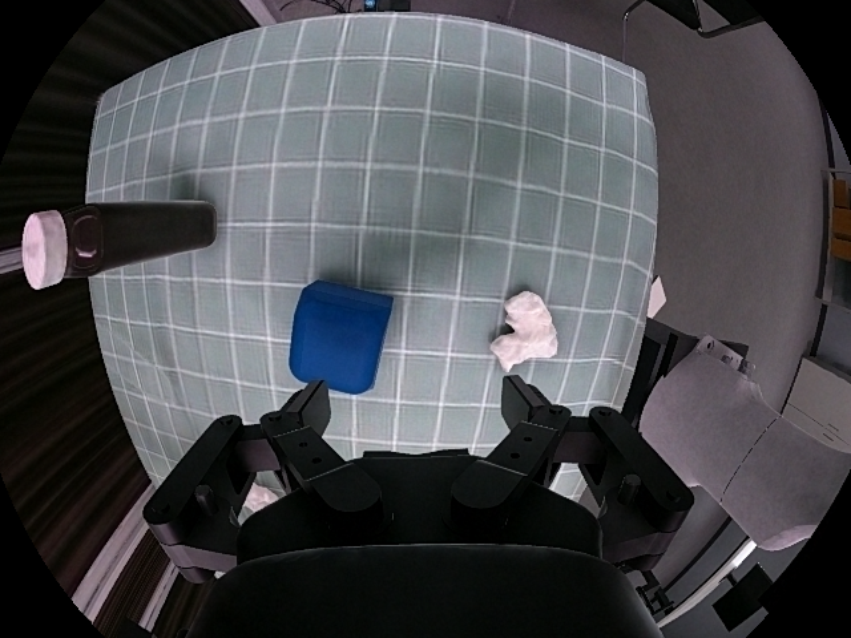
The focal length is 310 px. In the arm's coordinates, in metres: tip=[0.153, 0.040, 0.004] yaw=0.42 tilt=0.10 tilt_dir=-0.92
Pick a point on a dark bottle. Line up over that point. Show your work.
Dark bottle: at (189, 225)
Spot straight below the gripper: (411, 329)
Error right in the image ≈ -0.163 m
Error up in the image ≈ 0.096 m
Image right, in the arm's axes = (cos(yaw), sin(yaw)) = (cos(0.42), sin(0.42)) = (0.913, 0.408)
Image up, in the arm's axes = (-sin(yaw), cos(yaw)) = (-0.408, 0.913)
Move = error right × image right + error up × image up = -0.163 × (0.913, 0.408) + 0.096 × (-0.408, 0.913) = (-0.188, 0.021) m
Goal = tip + move = (0.153, 0.040) + (-0.188, 0.021) = (-0.035, 0.061) m
Length of the move = √((-0.188)² + 0.021²) = 0.189 m
Lined up before the move (within 0.02 m)? 0.189 ≥ 0.02, so no
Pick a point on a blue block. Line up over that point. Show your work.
Blue block: at (347, 342)
Spot straight below the gripper: (411, 329)
Error right in the image ≈ -0.041 m
Error up in the image ≈ 0.012 m (as if seen from straight overhead; perspective puts the point's pixel below the landing spot)
Image right, in the arm's axes = (cos(yaw), sin(yaw)) = (cos(0.42), sin(0.42)) = (0.913, 0.408)
Image up, in the arm's axes = (-sin(yaw), cos(yaw)) = (-0.408, 0.913)
Move = error right × image right + error up × image up = -0.041 × (0.913, 0.408) + 0.012 × (-0.408, 0.913) = (-0.042, -0.006) m
Goal = tip + move = (0.153, 0.040) + (-0.042, -0.006) = (0.111, 0.034) m
Length of the move = √((-0.042)² + (-0.006)²) = 0.042 m
Lined up before the move (within 0.02 m)? 0.042 ≥ 0.02, so no
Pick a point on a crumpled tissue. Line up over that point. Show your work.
Crumpled tissue: at (533, 323)
Spot straight below the gripper: (411, 329)
Error right in the image ≈ 0.094 m
Error up in the image ≈ 0.009 m
Image right, in the arm's axes = (cos(yaw), sin(yaw)) = (cos(0.42), sin(0.42)) = (0.913, 0.408)
Image up, in the arm's axes = (-sin(yaw), cos(yaw)) = (-0.408, 0.913)
Move = error right × image right + error up × image up = 0.094 × (0.913, 0.408) + 0.009 × (-0.408, 0.913) = (0.082, 0.047) m
Goal = tip + move = (0.153, 0.040) + (0.082, 0.047) = (0.235, 0.087) m
Length of the move = √(0.082² + 0.047²) = 0.095 m
Lined up before the move (within 0.02 m)? 0.095 ≥ 0.02, so no
